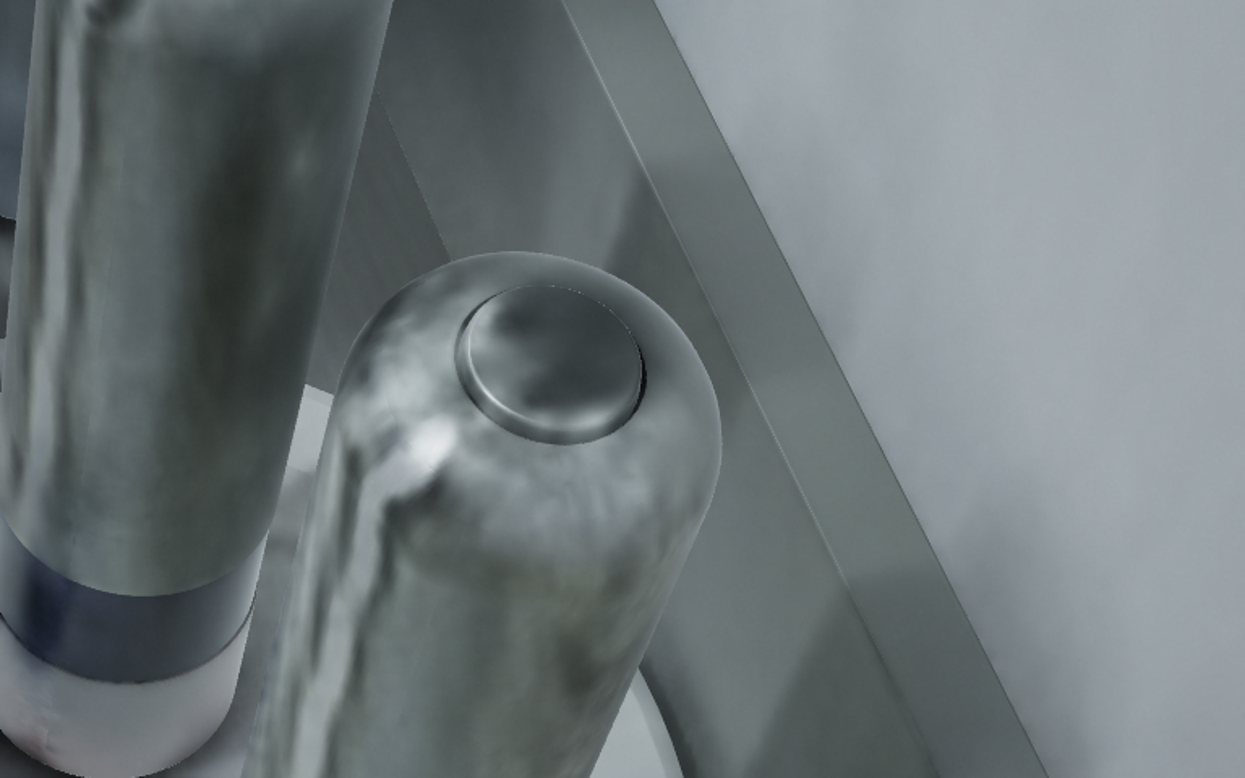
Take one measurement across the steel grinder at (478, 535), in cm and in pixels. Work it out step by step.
Actual size ≈ 4.8 cm
Edge pixels: (310, 494), (674, 584)
Size in the image = √((674 - 310)² + (584 - 494)²) = 375 px
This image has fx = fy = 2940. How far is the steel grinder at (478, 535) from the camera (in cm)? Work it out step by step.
Depth = focal length × actual size / size in the image = 2940 × 4.8 / 375 = 37.6 cm
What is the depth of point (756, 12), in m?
0.535
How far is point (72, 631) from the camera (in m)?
0.515
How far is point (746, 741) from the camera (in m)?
0.551
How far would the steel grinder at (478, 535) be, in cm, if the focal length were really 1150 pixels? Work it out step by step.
Depth = focal length × actual size / size in the image = 1150 × 4.8 / 375 = 14.7 cm
